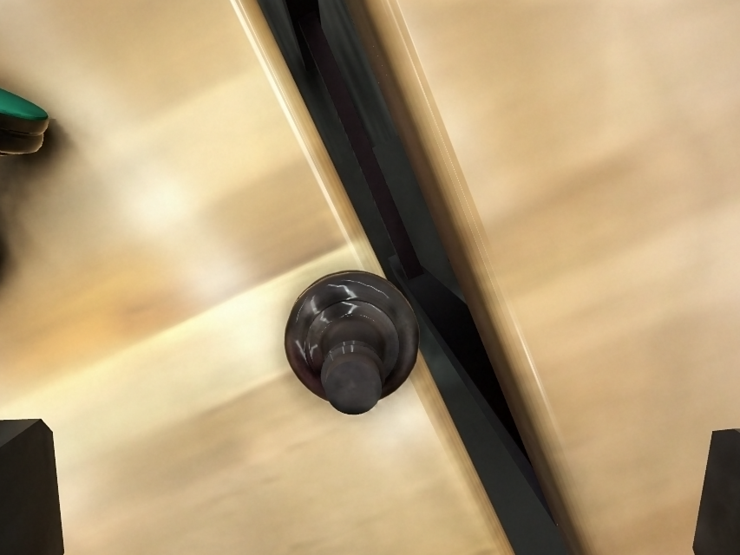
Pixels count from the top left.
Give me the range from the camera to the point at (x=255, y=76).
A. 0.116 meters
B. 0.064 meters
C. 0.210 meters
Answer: A.
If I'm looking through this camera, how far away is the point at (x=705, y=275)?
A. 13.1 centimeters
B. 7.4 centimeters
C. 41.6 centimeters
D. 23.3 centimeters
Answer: A.
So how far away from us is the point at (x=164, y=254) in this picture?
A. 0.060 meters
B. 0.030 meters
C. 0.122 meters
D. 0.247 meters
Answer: C.
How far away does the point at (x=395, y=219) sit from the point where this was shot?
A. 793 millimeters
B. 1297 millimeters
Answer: A.
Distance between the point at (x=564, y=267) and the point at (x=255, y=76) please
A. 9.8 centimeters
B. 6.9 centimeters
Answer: A.
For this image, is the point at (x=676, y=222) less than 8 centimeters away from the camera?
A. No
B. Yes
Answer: A.
